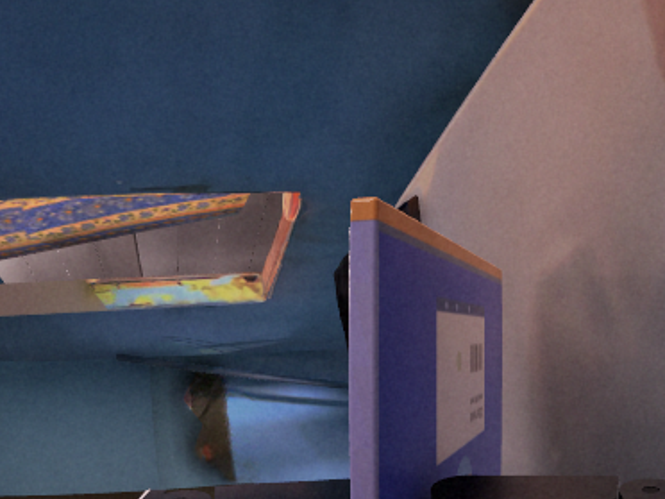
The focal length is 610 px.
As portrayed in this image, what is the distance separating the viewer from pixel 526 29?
298mm

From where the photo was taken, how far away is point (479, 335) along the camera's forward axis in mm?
232

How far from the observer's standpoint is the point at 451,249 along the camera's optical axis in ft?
0.642

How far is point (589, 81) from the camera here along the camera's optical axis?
24.8cm

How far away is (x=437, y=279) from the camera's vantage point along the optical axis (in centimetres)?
17.9

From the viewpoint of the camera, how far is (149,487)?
1899 millimetres

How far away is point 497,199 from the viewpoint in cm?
33.0

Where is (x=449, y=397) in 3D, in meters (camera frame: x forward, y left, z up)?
(0.187, -0.037, -0.047)

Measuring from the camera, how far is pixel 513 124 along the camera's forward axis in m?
0.313

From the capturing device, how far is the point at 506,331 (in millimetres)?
320
